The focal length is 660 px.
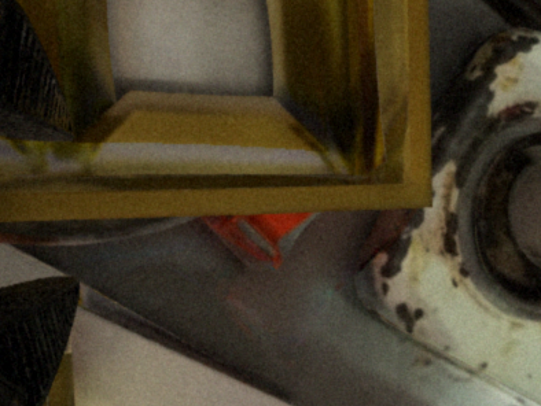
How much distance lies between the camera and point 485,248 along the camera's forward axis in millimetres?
420

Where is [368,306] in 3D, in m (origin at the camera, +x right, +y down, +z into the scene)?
(0.064, 0.067, 0.419)

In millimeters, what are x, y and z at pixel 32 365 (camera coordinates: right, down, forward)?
(-56, 39, 157)

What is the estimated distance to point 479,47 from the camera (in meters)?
0.445

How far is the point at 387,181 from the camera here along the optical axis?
26.0cm

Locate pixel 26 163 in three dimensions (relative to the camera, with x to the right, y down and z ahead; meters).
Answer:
(-0.084, -0.013, 0.232)

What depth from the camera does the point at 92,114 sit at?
0.808ft

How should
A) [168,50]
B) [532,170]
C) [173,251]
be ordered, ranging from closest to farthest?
[168,50] < [173,251] < [532,170]

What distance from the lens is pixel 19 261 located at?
1.136ft

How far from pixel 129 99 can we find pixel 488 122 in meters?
0.260

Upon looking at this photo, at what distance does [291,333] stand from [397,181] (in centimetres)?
19.1

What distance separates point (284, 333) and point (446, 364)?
0.125 metres

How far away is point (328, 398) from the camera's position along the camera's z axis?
0.424 m

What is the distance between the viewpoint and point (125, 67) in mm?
265

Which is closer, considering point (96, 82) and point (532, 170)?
point (96, 82)

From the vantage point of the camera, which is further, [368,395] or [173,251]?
[368,395]

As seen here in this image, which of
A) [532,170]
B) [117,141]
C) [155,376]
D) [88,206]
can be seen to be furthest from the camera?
[532,170]

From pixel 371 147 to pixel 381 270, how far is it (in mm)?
160

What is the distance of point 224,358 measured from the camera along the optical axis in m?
0.402

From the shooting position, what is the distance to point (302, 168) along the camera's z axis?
0.266m

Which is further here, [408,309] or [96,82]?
[408,309]

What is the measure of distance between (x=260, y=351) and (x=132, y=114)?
0.688 ft

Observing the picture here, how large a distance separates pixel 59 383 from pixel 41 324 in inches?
5.63
